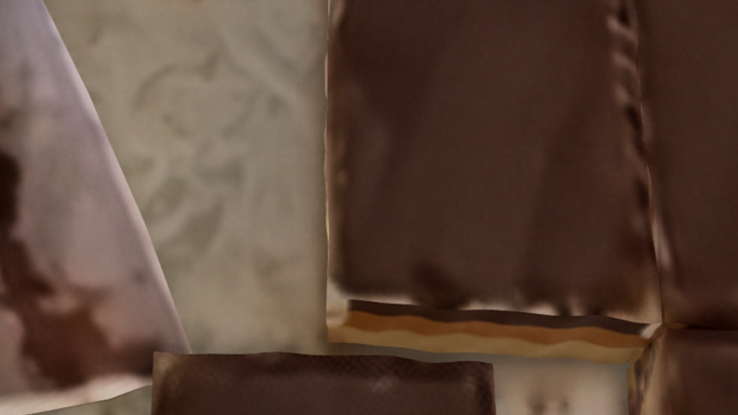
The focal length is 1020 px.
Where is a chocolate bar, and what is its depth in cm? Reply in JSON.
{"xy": [470, 51], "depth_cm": 18.5}
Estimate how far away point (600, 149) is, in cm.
17.6
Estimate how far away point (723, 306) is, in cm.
16.7
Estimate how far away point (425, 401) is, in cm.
16.0
